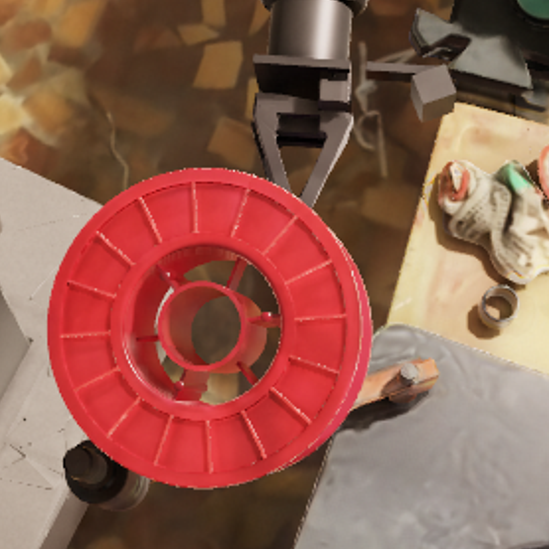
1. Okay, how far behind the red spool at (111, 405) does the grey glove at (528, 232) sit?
40 centimetres
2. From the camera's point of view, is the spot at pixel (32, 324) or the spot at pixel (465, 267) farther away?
The spot at pixel (32, 324)
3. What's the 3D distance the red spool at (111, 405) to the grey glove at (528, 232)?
52 centimetres
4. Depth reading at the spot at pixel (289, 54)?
109 centimetres
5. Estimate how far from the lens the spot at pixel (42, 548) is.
189 centimetres
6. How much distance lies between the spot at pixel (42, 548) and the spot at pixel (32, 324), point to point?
27 centimetres
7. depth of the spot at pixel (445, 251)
142 centimetres
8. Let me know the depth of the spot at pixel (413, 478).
132 centimetres
